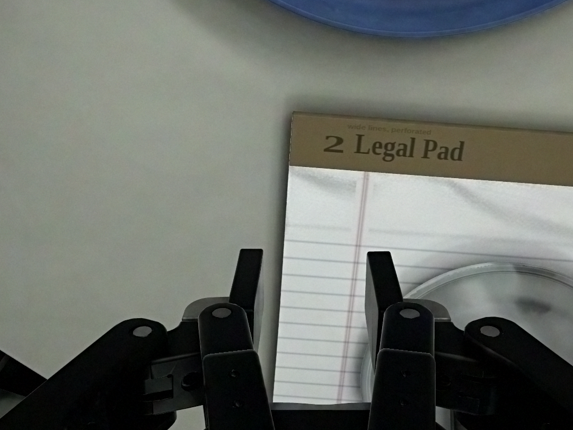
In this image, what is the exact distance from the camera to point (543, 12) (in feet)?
0.879

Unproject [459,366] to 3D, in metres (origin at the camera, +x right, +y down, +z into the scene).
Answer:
(0.041, 0.036, 0.157)

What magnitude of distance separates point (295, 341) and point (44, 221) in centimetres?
13.2

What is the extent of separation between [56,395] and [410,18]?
0.193 metres

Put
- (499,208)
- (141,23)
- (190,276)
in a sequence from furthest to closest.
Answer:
(190,276)
(499,208)
(141,23)

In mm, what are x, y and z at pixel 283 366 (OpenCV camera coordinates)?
(-2, 75, 332)

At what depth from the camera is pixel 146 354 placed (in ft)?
0.500

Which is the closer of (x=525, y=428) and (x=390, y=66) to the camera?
(x=525, y=428)

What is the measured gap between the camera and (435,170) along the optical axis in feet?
0.947

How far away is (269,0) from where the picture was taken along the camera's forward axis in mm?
249

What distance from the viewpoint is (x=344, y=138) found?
0.932 ft

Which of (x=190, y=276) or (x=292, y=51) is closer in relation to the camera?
(x=292, y=51)

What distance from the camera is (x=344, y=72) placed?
0.280m

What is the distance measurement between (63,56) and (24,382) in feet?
1.003

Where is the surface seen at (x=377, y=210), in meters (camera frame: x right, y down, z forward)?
(0.041, -0.002, 0.297)

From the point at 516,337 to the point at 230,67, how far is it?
0.174 m

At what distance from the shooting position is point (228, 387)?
0.431 feet

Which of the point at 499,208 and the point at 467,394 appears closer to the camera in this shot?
the point at 467,394

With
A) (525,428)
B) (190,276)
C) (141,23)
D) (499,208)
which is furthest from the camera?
(190,276)

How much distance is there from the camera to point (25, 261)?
32.0 cm

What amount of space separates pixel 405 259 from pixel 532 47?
4.22 inches

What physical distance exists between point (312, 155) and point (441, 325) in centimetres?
13.3

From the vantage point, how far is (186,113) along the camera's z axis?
289 mm
